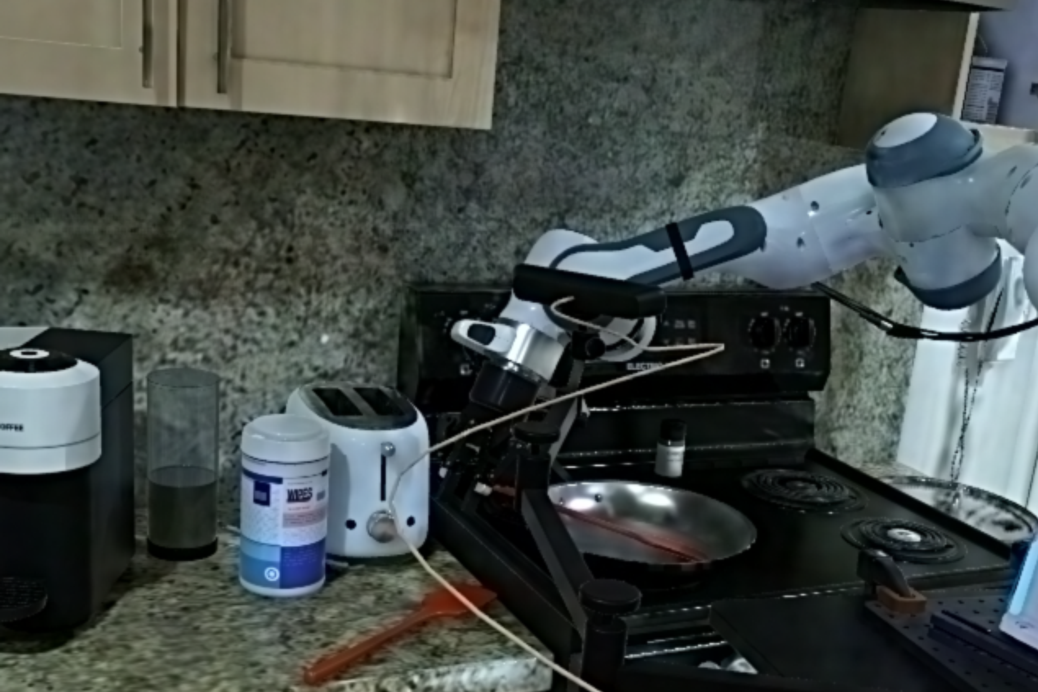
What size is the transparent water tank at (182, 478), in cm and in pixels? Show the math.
Physical size ≈ 24.9 cm
Edge pixels: (182, 368), (182, 560)
Size in pixels = 560 - 368 = 192 px
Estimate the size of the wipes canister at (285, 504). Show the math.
Physical size ≈ 22.7 cm
Edge pixels: (285, 413), (285, 596)
Size in pixels = 596 - 413 = 183 px
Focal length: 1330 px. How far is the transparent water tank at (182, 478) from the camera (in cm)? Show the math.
Distance from the camera = focal length * physical size / size in pixels = 1330 * 24.9 / 192 = 172.5 cm
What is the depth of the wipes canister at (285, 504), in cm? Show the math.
Distance from the camera = focal length * physical size / size in pixels = 1330 * 22.7 / 183 = 165.0 cm
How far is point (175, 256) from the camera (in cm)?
180.4
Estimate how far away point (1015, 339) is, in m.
2.549
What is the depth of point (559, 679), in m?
1.594
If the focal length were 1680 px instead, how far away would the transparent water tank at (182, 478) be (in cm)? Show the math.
Distance from the camera = focal length * physical size / size in pixels = 1680 * 24.9 / 192 = 217.9 cm
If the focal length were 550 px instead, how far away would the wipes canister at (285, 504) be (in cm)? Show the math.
Distance from the camera = focal length * physical size / size in pixels = 550 * 22.7 / 183 = 68.2 cm
